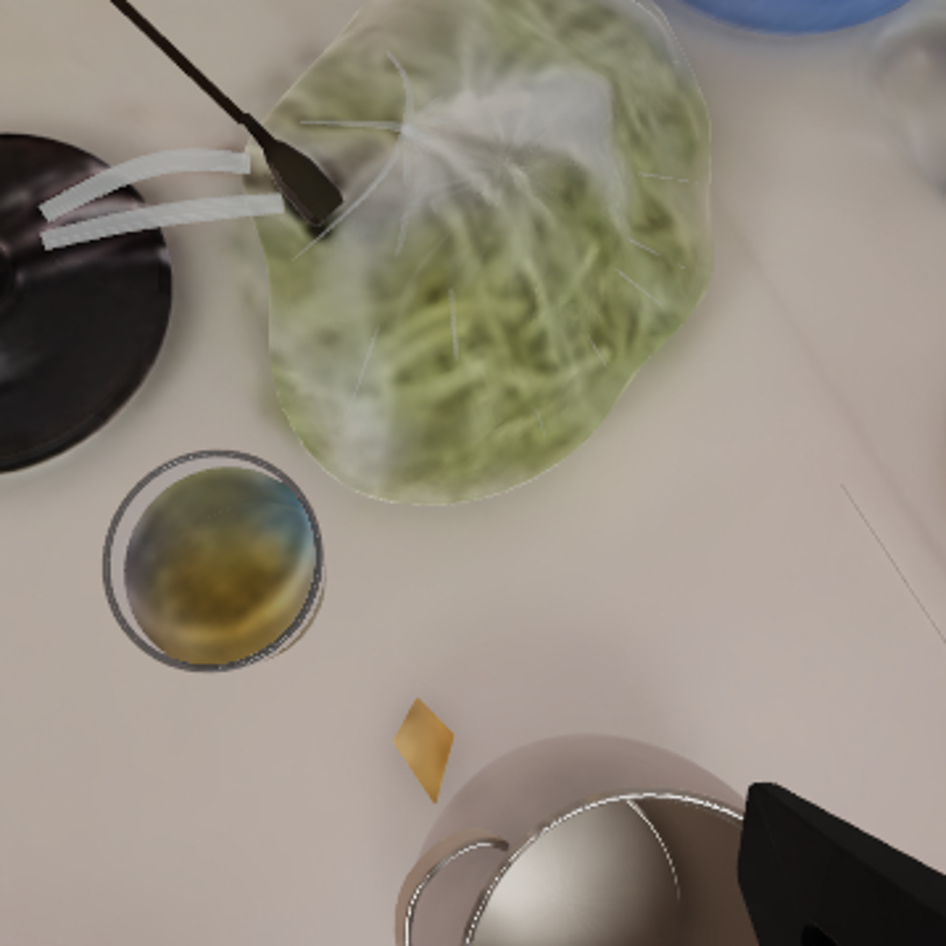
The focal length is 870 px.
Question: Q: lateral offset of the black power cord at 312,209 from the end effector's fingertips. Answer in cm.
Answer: left by 1.8 cm

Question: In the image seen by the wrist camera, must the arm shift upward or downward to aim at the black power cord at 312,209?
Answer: up

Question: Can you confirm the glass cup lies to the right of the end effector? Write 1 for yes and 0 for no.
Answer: 0

